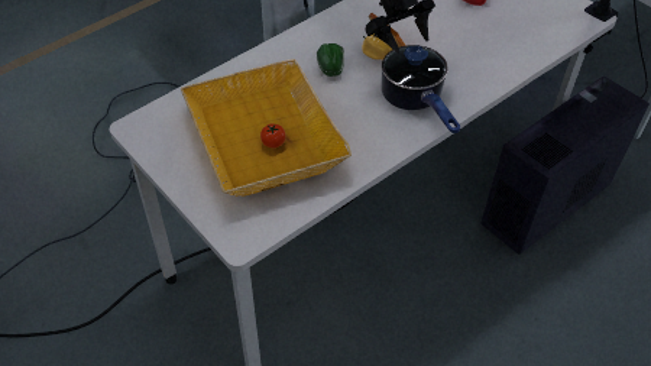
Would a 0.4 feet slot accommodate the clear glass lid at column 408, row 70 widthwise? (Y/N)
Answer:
N.
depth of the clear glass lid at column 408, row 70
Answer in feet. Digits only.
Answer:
6.3
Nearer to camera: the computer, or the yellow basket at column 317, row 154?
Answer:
yellow basket
